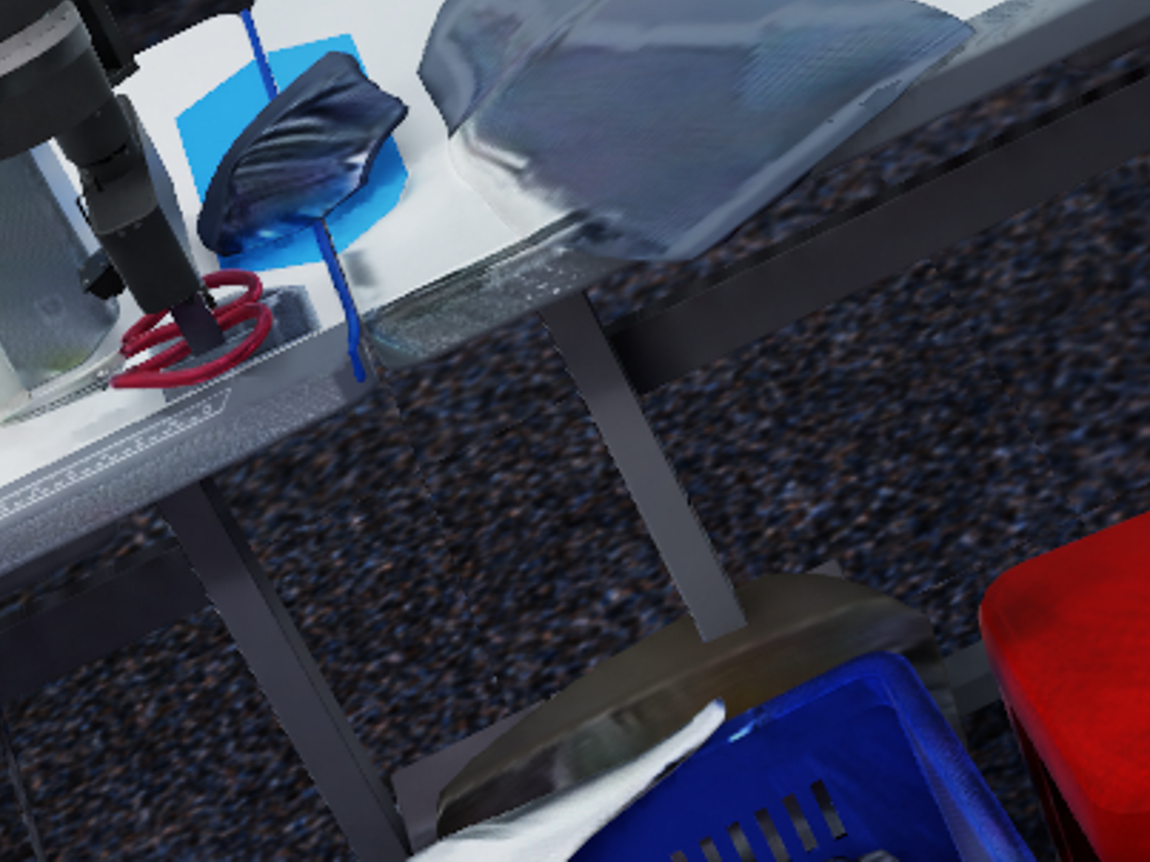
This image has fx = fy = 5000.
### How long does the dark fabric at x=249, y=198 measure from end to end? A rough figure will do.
16 cm

